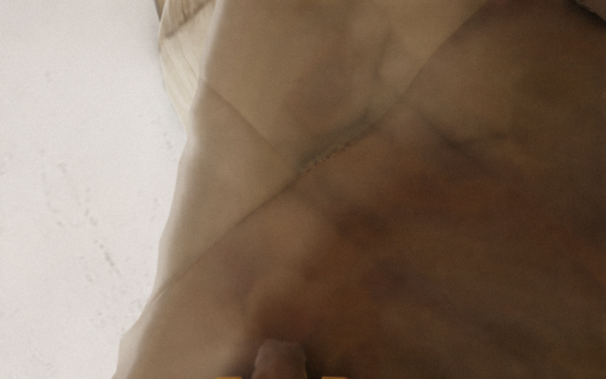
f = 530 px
1. Depth to the spot at (474, 269), please. Reply in plain English.
Estimated at 0.114 m.
2. Depth to the spot at (559, 20), please. Reply in plain English.
Estimated at 0.145 m.
3. Depth to the spot at (355, 103), please. Reply in plain English.
Estimated at 0.150 m.
4. Depth to the spot at (150, 335), please. Reply in plain English.
Estimated at 0.119 m.
5. Depth to the spot at (483, 237), please. Reply in plain English.
Estimated at 0.117 m.
6. Depth to the spot at (256, 335), please. Reply in plain English.
Estimated at 0.103 m.
